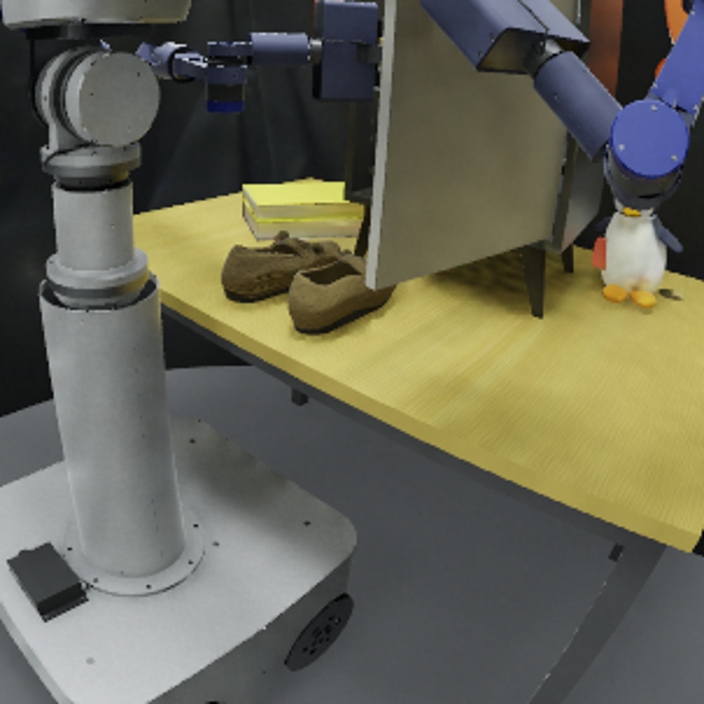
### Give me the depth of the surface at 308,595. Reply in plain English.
93.4 cm or so.

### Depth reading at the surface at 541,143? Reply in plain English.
Maybe 73.2 cm.

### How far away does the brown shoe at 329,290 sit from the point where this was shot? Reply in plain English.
78.8 cm.

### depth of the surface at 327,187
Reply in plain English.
Close to 126.7 cm.

